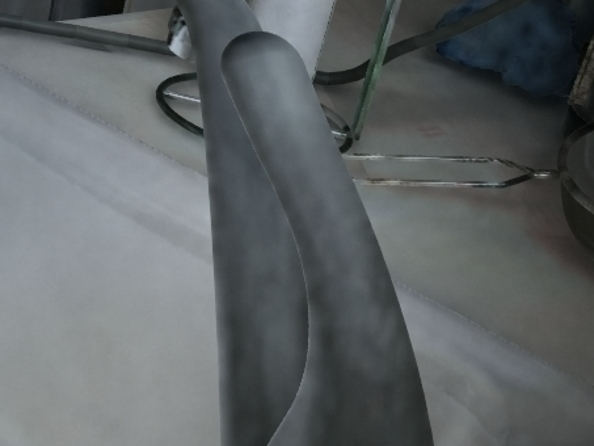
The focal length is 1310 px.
The nearer to the camera, of the thin green rod at pixel (358, 118) and the spot at (470, 424), is the spot at (470, 424).
The nearer to the camera, of the grey cord at pixel (3, 20) and the spot at (430, 357), is the spot at (430, 357).
The nearer to the camera, of the spot at (551, 91) and the spot at (190, 299), is the spot at (190, 299).
The nearer to the camera, of the spot at (161, 331) and the spot at (81, 42), is the spot at (161, 331).
